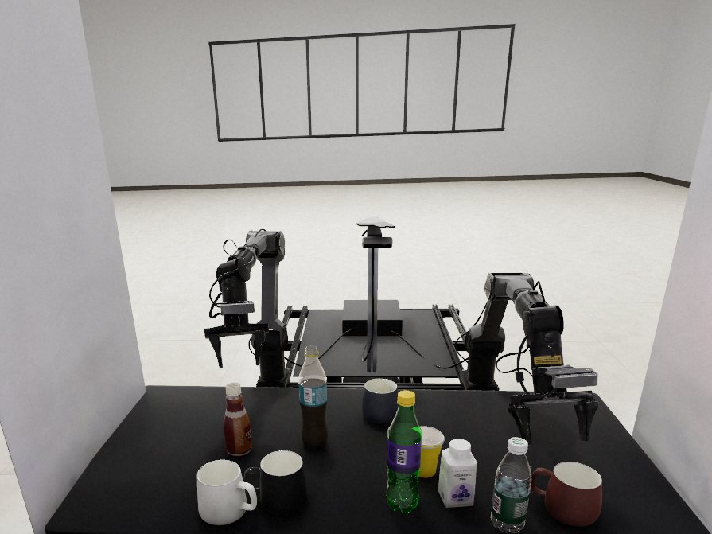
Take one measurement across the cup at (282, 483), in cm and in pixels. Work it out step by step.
Actual span ≈ 12.1 cm
Edge pixels: (264, 457), (300, 509)
Span in the image = √((300 − 264)² + (509 − 457)²) = 63 px
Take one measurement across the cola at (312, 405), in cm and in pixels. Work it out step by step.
Actual span ≈ 24.0 cm
Edge pixels: (312, 345), (313, 448)
Span in the image = √((313 − 312)² + (448 − 345)²) = 103 px
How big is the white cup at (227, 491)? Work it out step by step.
Actual span ≈ 12.0 cm
Edge pixels: (227, 459), (227, 524)
Span in the image = 524 − 459 = 65 px
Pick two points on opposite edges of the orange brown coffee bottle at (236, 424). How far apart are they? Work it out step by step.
Actual span ≈ 17.0 cm
Edge pixels: (232, 382), (240, 455)
Span in the image = √((240 − 232)² + (455 − 382)²) = 73 px
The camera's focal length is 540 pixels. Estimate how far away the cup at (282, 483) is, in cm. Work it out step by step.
Depth = focal length × actual span / span in the image = 540 × 12.1 / 63 = 103.7 cm
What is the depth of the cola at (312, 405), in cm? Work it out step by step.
Depth = focal length × actual span / span in the image = 540 × 24.0 / 103 = 125.8 cm
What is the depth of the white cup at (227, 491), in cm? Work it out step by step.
Depth = focal length × actual span / span in the image = 540 × 12.0 / 65 = 99.7 cm
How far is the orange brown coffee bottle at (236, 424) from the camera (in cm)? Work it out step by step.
Depth = focal length × actual span / span in the image = 540 × 17.0 / 73 = 125.8 cm
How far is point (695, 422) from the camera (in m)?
1.018
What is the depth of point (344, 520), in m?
1.018
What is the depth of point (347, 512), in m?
1.038
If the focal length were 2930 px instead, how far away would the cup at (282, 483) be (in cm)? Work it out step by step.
Depth = focal length × actual span / span in the image = 2930 × 12.1 / 63 = 562.7 cm
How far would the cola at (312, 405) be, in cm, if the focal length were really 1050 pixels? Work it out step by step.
Depth = focal length × actual span / span in the image = 1050 × 24.0 / 103 = 244.7 cm
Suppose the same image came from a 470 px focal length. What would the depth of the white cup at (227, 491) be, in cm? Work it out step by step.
Depth = focal length × actual span / span in the image = 470 × 12.0 / 65 = 86.8 cm
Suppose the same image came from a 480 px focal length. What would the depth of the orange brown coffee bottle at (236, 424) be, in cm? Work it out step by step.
Depth = focal length × actual span / span in the image = 480 × 17.0 / 73 = 111.8 cm
